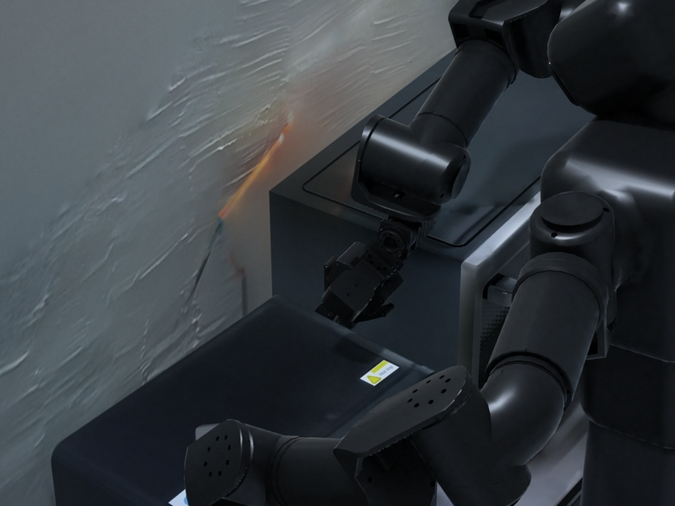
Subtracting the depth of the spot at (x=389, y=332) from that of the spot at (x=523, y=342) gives -2.6 feet.
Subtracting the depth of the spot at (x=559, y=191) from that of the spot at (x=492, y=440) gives -1.0 feet.
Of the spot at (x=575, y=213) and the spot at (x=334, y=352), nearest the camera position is the spot at (x=575, y=213).
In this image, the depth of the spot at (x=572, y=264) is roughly 6.0 feet.
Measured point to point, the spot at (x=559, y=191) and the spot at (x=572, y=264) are 0.5 feet apart.
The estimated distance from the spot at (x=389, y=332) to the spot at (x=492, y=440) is 2.9 feet.
